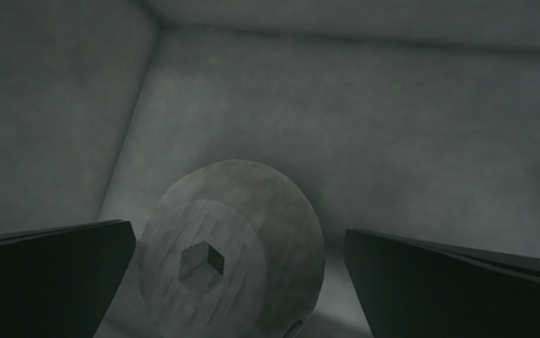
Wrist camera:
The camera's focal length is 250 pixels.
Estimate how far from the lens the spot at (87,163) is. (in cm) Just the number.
11.4
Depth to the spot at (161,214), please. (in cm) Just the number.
7.0
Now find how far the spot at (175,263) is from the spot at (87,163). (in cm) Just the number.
8.3
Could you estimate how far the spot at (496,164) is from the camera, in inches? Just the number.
3.9
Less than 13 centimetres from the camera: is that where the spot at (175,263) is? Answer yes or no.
yes
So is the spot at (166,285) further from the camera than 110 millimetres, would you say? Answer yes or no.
no
